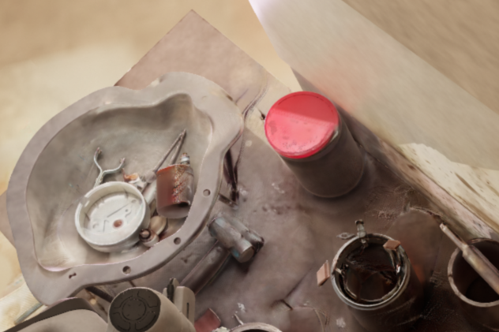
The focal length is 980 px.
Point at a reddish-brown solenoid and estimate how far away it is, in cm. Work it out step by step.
Position in the image: (168, 200)
Endpoints: (175, 164), (175, 218)
Span in pixels = 218 − 164 = 54 px
True span ≈ 9.1 cm
Depth = focal length × true span / span in pixels = 980 × 9.1 / 54 = 165.1 cm
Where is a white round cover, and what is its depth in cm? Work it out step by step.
Position in the image: (125, 211)
Endpoints: (86, 242), (138, 190)
Span in pixels = √((138 − 86)² + (242 − 190)²) = 74 px
True span ≈ 12.3 cm
Depth = focal length × true span / span in pixels = 980 × 12.3 / 74 = 162.9 cm
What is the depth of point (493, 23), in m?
0.812
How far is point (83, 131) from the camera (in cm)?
169.7
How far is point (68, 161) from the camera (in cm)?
170.6
